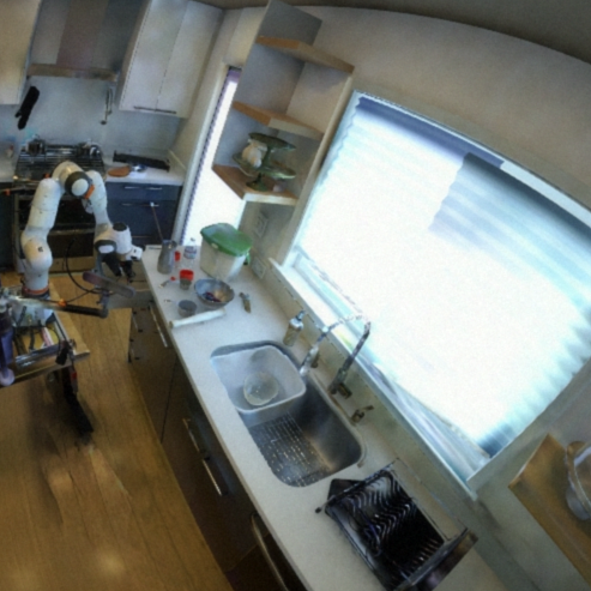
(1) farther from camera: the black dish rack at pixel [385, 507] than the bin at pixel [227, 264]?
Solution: No
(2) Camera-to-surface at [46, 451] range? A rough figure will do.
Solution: Somewhere near 1.6 meters.
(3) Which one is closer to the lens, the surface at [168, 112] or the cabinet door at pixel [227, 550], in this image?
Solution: The cabinet door at pixel [227, 550].
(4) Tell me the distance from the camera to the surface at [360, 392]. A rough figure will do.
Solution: Somewhere near 1.5 meters.
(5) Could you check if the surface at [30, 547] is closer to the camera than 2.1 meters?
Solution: Yes
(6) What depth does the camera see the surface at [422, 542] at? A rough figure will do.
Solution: Approximately 1.0 meters.
